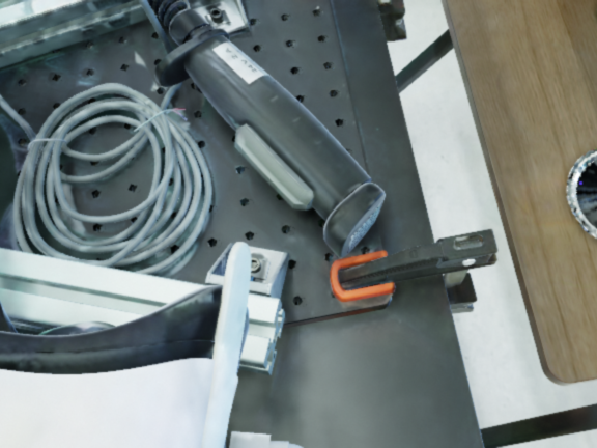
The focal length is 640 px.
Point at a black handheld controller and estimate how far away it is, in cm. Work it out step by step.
Pixel: (249, 88)
Edge pixels: (235, 139), (284, 88)
Apparent size = √((284 - 235)² + (139 - 88)²) = 71 px
Real size ≈ 4.8 cm
Depth = focal length × real size / apparent size = 640 × 4.8 / 71 = 43.3 cm
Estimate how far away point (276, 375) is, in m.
0.415
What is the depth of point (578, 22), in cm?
62.2
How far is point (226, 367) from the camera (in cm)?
28.5
